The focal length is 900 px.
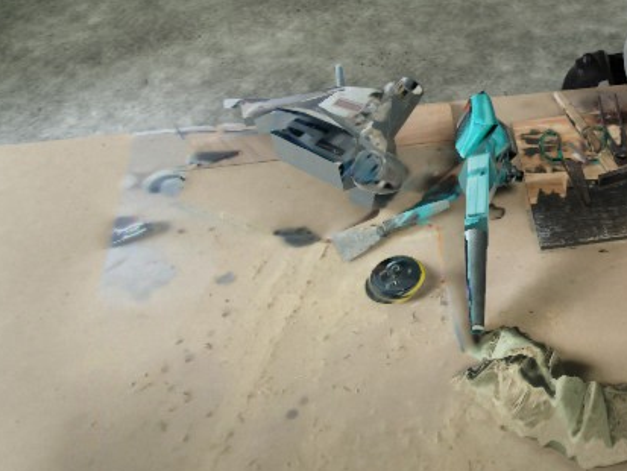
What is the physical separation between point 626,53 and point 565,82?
260 mm

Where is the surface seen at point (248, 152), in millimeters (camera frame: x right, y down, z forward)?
(-138, -178, 1932)

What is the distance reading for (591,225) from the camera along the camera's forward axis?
5.184 ft

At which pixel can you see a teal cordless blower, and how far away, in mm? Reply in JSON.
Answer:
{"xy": [485, 134], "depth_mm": 1572}

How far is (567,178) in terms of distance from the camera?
1674 millimetres

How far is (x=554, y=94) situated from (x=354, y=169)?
0.498 metres

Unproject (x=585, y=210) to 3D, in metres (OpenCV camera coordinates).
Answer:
(0.499, -0.045, 1.608)

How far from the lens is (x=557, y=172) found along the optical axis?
169.0cm

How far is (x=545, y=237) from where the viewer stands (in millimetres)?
1583

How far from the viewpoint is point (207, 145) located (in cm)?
197.8

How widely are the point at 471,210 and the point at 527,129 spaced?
0.345 m

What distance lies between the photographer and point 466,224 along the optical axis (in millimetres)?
1535

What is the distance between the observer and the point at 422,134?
6.101ft

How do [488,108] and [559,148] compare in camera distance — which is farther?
[559,148]

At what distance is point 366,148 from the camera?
1660 millimetres

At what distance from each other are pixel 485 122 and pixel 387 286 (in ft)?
1.107
